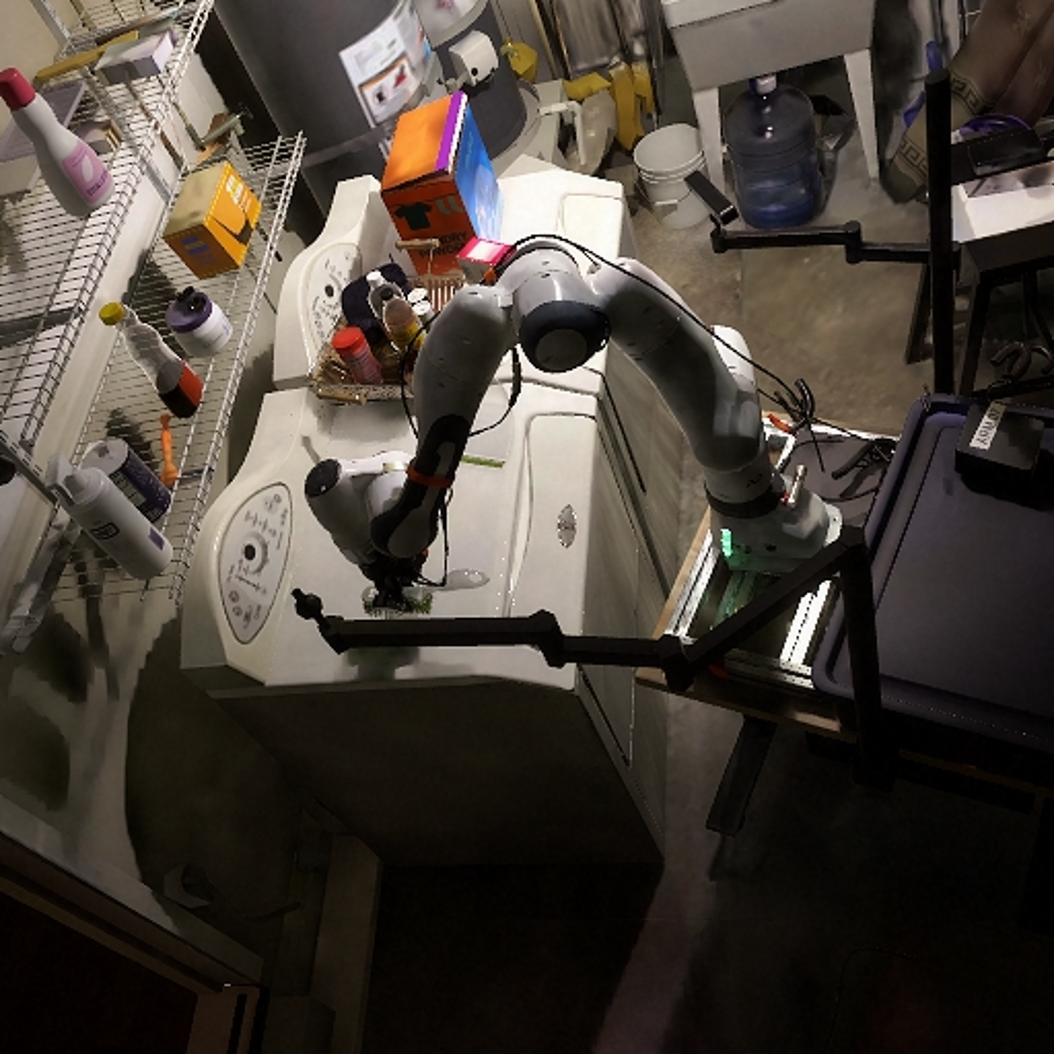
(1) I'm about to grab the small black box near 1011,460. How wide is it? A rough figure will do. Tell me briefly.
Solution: 12 centimetres wide.
